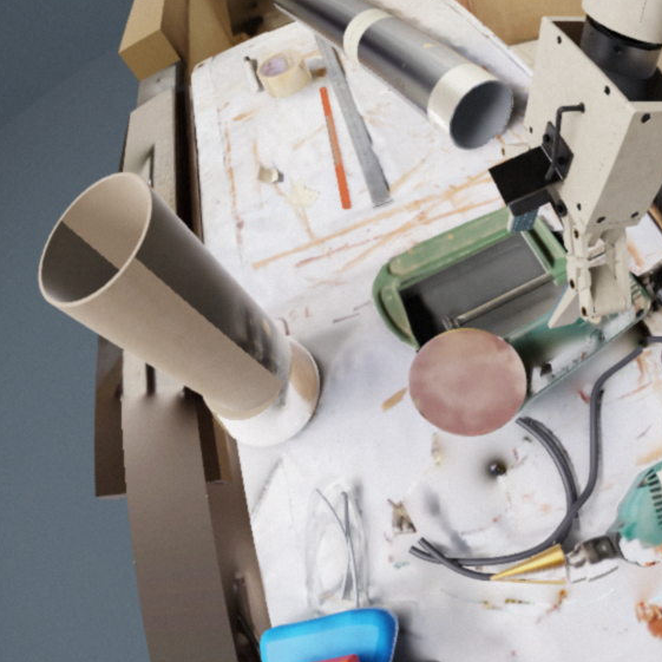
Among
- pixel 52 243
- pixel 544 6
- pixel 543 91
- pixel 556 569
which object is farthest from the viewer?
pixel 544 6

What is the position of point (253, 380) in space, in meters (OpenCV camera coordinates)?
(-0.068, 0.043, 0.403)

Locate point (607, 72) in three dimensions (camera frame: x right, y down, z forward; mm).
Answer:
(118, -109, 154)

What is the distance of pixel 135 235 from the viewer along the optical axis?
0.344 m

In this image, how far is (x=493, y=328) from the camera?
0.473 metres

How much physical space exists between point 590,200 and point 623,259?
54 mm

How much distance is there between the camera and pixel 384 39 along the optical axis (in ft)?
1.919

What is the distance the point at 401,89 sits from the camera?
0.581 metres

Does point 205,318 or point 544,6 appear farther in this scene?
point 544,6

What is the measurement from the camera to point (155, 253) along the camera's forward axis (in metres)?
0.258

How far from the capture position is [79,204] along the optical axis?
29.6 cm

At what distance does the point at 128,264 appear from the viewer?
0.242 metres

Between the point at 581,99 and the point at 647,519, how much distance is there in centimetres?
32.3

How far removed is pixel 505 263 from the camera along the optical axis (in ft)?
1.636

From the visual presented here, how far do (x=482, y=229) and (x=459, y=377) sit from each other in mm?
226

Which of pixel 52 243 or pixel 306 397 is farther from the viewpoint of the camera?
pixel 306 397

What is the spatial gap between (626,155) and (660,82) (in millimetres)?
41

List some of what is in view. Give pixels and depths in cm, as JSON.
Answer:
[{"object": "black power cables", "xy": [563, 467], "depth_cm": 38.8}, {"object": "green angle grinder", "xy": [502, 385], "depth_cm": 34.9}, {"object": "gray pipe", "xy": [402, 65], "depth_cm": 56.1}, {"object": "steel ruler", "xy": [364, 152], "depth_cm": 63.4}]
